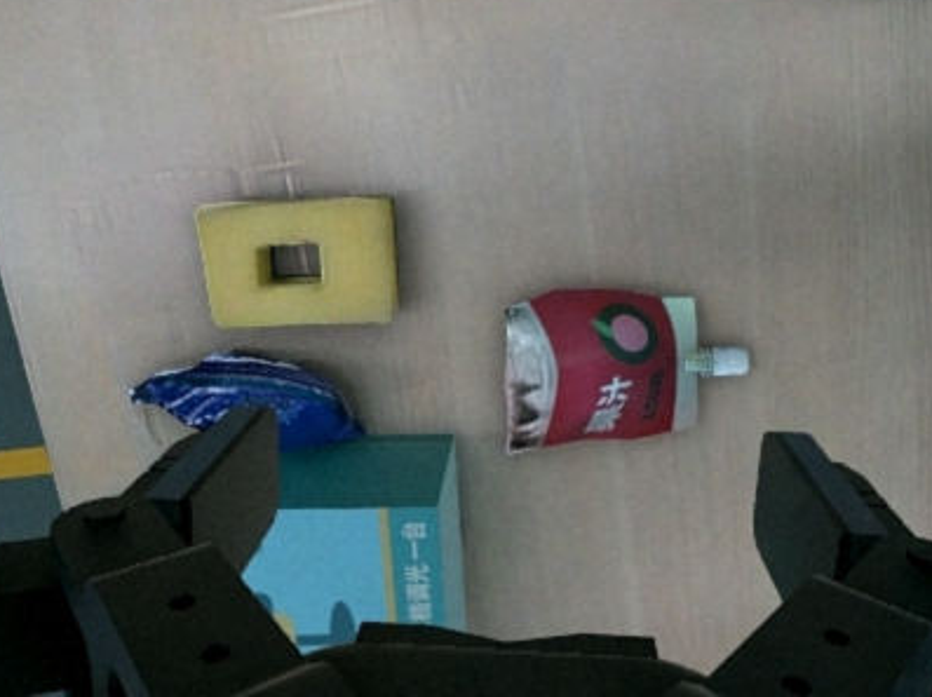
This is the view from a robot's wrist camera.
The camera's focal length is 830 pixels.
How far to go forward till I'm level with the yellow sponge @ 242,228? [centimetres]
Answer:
It's 27.9 centimetres.
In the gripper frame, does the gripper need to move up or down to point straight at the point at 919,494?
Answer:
In gripper coordinates, the vertical direction toward the point at 919,494 is down.
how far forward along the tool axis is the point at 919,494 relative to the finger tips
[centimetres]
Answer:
Approximately 30.8 centimetres.
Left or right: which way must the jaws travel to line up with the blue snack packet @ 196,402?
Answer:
Left!
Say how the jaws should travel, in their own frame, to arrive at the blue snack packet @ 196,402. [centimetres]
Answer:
It's 18.2 centimetres left, 10.0 centimetres down and 27.9 centimetres forward.
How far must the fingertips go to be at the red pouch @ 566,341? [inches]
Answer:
I estimate 11.5 inches.
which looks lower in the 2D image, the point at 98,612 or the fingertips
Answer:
The point at 98,612 is lower in the 2D image.
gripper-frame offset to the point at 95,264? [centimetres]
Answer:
Measured from the fingertips in the end effector's frame, the point at 95,264 lies 24.4 centimetres left, 2.8 centimetres down and 30.5 centimetres forward.
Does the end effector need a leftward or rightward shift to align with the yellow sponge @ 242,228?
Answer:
Left, as far as I can tell.
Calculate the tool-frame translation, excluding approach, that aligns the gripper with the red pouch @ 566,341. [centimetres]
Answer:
Go 2.0 centimetres right and 6.4 centimetres down.
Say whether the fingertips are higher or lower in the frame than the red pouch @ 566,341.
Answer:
In the frame, the fingertips appear lower than the red pouch @ 566,341.
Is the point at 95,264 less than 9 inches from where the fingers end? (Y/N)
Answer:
N
